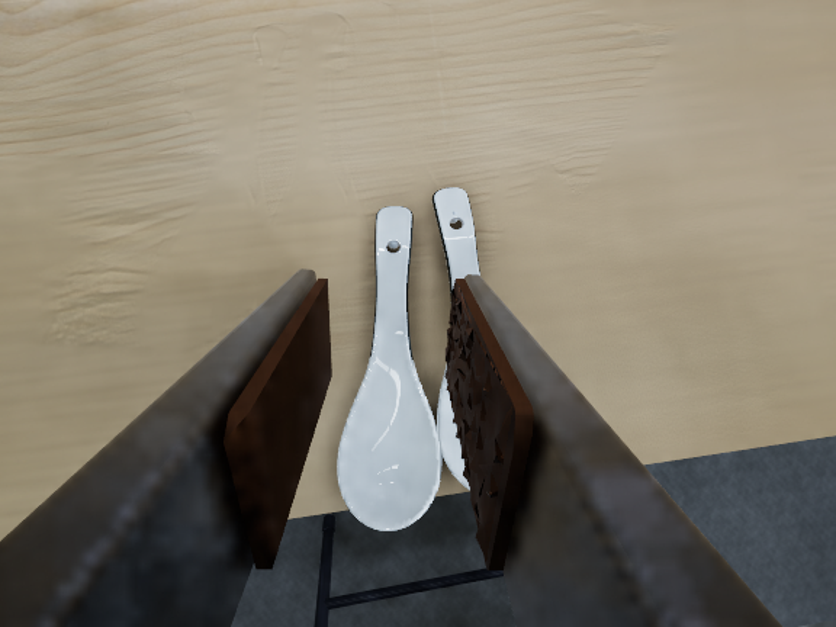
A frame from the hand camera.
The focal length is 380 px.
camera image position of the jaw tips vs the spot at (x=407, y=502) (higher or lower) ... Higher.
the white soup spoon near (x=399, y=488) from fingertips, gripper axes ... Right: 0.0 in, down: 3.8 in and forward: 1.7 in.
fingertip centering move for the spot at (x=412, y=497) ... Right: 0.3 in and down: 3.8 in.
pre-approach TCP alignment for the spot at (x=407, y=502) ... Right: 0.2 in and down: 3.8 in.
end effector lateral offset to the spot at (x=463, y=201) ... Right: 1.2 in.
